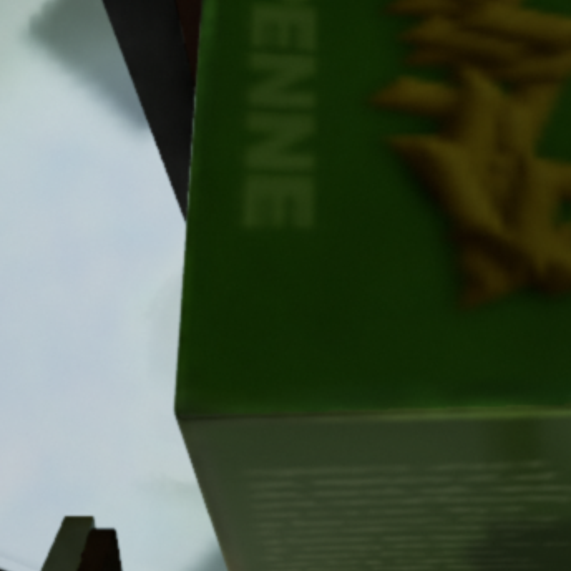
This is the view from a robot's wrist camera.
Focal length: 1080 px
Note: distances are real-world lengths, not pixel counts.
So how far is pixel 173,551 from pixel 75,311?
roughly 81 mm
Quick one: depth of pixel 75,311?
roughly 342 mm
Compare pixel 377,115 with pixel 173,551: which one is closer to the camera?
pixel 377,115
